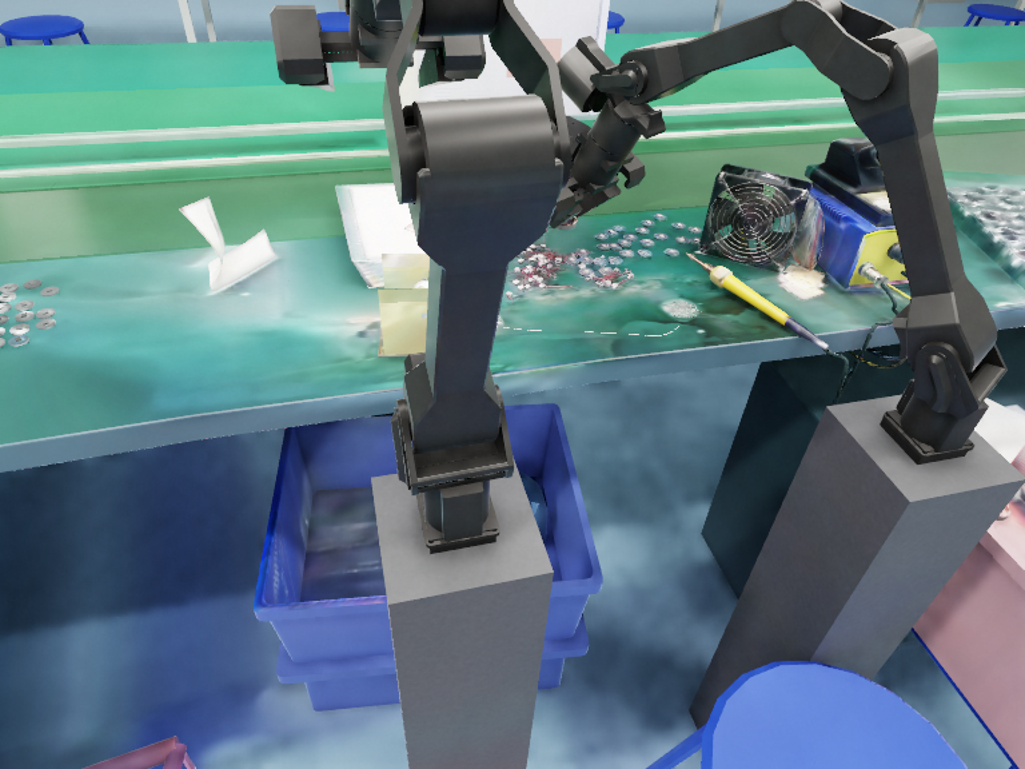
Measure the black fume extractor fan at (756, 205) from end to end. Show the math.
Real span: about 13.0 cm
Edge pixels: (742, 262), (766, 171)
Span in pixels = sqrt((766 - 742)^2 + (262 - 171)^2) = 94 px
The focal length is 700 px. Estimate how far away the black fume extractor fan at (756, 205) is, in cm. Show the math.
Depth = focal length * real span / span in pixels = 700 * 13.0 / 94 = 96.8 cm
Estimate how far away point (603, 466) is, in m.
1.70
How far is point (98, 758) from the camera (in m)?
1.15
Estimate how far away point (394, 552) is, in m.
0.60
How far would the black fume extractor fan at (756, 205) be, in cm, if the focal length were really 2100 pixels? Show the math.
Depth = focal length * real span / span in pixels = 2100 * 13.0 / 94 = 290.4 cm
